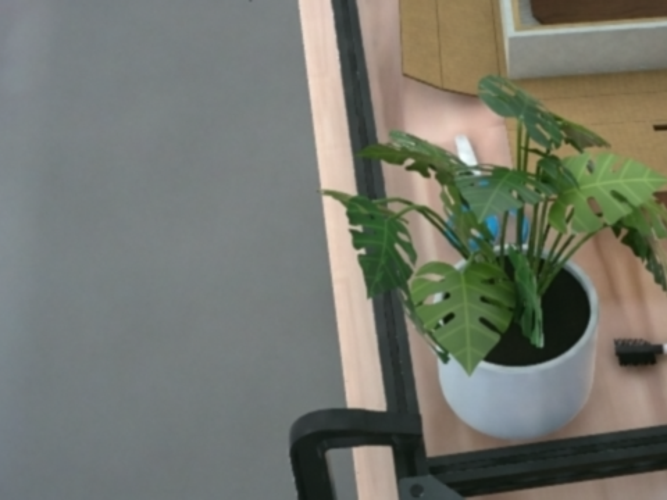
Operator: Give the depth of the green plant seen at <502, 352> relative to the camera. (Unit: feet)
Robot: 2.8
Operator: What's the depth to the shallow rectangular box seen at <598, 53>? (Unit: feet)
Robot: 3.6
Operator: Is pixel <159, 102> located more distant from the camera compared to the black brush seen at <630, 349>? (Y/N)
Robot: Y
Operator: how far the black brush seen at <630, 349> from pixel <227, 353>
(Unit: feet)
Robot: 3.7
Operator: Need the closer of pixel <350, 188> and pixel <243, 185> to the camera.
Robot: pixel <350, 188>
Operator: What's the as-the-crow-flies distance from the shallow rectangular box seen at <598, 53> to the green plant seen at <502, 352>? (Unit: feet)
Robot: 1.1
